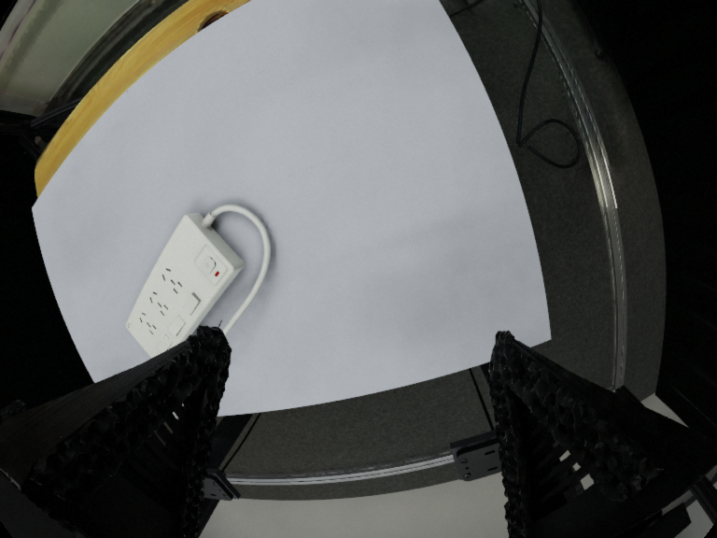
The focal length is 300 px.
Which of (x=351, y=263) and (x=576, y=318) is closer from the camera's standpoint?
(x=351, y=263)

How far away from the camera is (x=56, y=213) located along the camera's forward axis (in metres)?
0.348

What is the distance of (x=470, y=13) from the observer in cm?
68.7

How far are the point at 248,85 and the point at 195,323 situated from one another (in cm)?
28.2

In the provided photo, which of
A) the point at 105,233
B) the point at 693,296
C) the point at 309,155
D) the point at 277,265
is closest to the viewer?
the point at 309,155

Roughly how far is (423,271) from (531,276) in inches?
4.72

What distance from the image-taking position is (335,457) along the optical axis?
1141 mm

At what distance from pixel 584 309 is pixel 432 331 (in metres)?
0.925

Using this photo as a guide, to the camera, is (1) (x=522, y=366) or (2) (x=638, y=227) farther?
(2) (x=638, y=227)

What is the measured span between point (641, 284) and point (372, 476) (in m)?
1.374

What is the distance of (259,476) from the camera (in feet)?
4.036

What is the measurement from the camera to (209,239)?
0.293 meters

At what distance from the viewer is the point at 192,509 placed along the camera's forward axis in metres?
0.061

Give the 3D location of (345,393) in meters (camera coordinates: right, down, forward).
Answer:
(-0.015, 0.151, 0.345)

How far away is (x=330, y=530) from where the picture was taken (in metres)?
1.334

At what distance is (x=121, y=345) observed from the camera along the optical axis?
0.385m

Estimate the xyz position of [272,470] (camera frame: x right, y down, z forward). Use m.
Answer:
(-0.427, 0.996, 1.222)
